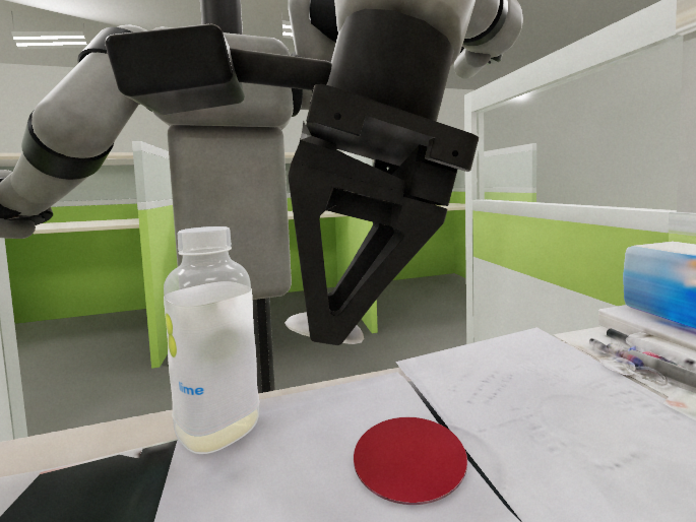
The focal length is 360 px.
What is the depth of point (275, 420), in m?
0.326
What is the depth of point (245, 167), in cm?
55.9
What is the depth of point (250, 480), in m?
0.260
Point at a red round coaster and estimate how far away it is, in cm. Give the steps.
Position in the image: (392, 458)
Edge pixels: (353, 461), (467, 461)
Apparent size = 467 − 353 = 114 px
Real size ≈ 8.6 cm
Depth = focal length × real size / apparent size = 360 × 8.6 / 114 = 27.2 cm
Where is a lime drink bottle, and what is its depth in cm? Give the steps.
Position in the image: (220, 324)
Edge pixels: (204, 253), (218, 449)
Apparent size = √((218 − 204)² + (449 − 253)²) = 196 px
Real size ≈ 15.5 cm
Depth = focal length × real size / apparent size = 360 × 15.5 / 196 = 28.5 cm
